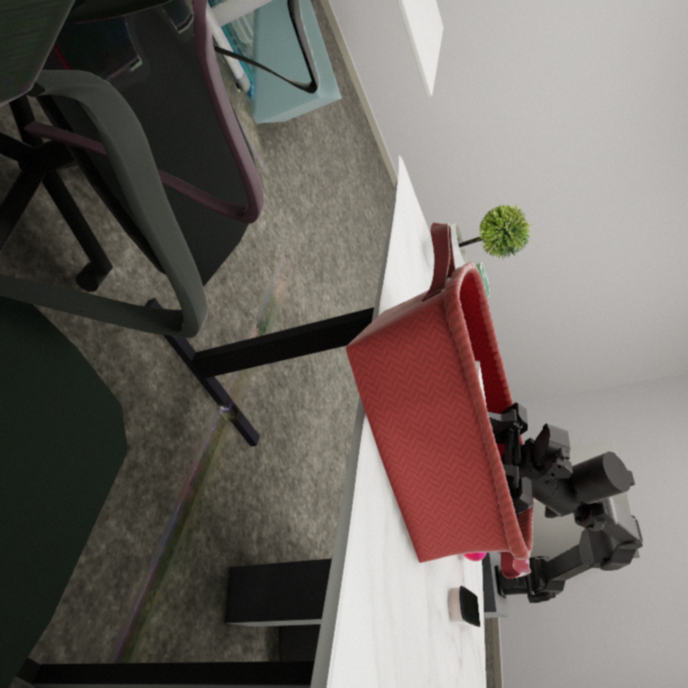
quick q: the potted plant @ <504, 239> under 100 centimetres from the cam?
No.
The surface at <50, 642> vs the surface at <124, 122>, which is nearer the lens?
The surface at <124, 122> is nearer.
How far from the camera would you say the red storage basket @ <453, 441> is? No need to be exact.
It's about 74 centimetres away.
